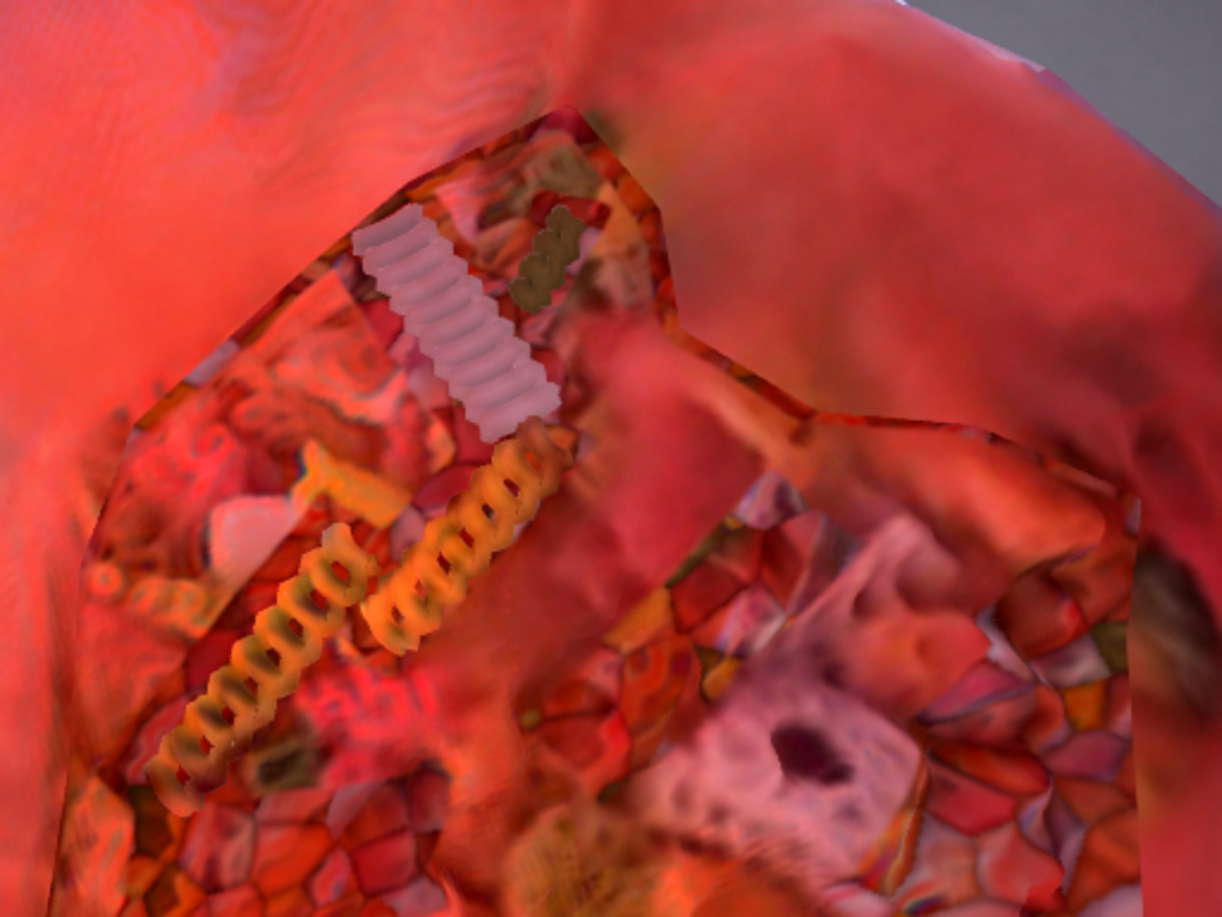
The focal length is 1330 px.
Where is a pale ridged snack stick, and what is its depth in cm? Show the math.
Position in the image: (488, 399)
Endpoints: (420, 345), (489, 296)
Apparent size = √((489 - 420)² + (345 - 296)²) = 85 px
True size ≈ 1.6 cm
Depth = focal length × true size / apparent size = 1330 × 1.6 / 85 = 25.0 cm
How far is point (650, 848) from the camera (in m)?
0.211
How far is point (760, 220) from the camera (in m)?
0.220
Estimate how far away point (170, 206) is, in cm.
21.6
